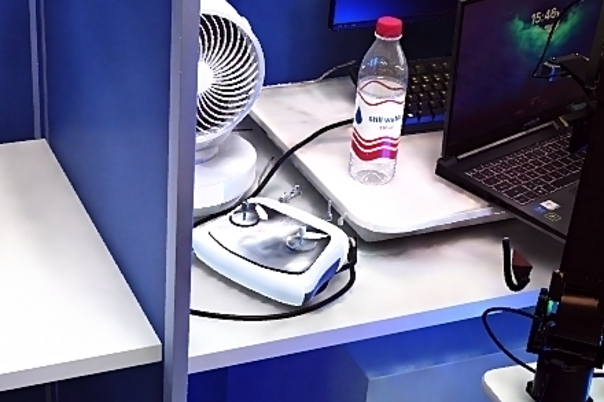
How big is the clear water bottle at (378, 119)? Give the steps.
Physical span ≈ 20.3 cm
Edge pixels: (371, 185), (387, 38)
Span in pixels = √((387 − 371)² + (185 − 38)²) = 148 px
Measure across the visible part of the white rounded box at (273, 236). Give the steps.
Physical span ≈ 16.0 cm
Edge pixels: (228, 214), (338, 269)
Span in pixels = √((338 − 228)² + (269 − 214)²) = 123 px
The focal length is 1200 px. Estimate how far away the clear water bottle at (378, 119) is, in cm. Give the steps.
Distance from the camera = focal length × physical span / span in pixels = 1200 × 20.3 / 148 = 164.6 cm
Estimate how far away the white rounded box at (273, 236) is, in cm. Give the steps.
Distance from the camera = focal length × physical span / span in pixels = 1200 × 16.0 / 123 = 156.1 cm
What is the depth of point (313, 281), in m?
1.449
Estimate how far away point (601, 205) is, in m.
1.265
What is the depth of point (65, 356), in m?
1.383
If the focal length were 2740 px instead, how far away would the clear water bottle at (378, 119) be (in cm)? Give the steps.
Distance from the camera = focal length × physical span / span in pixels = 2740 × 20.3 / 148 = 375.8 cm
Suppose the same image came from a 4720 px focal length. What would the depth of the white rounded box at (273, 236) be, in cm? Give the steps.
Distance from the camera = focal length × physical span / span in pixels = 4720 × 16.0 / 123 = 614.0 cm
